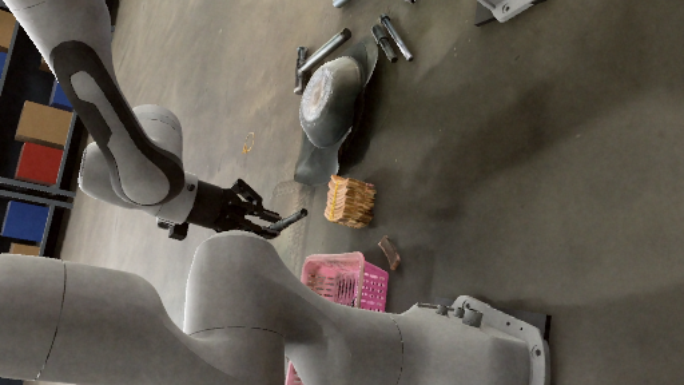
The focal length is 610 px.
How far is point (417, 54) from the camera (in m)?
1.096
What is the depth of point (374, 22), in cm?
125.4
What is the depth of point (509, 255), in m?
0.807
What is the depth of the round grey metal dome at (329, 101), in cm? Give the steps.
Physical size ≈ 19.4 cm
Opposite edges: (317, 146), (342, 57)
Size in the image = sqrt((342 - 317)^2 + (146 - 57)^2) = 92 px
Depth = focal length * physical size / size in the image = 610 * 19.4 / 92 = 128.6 cm
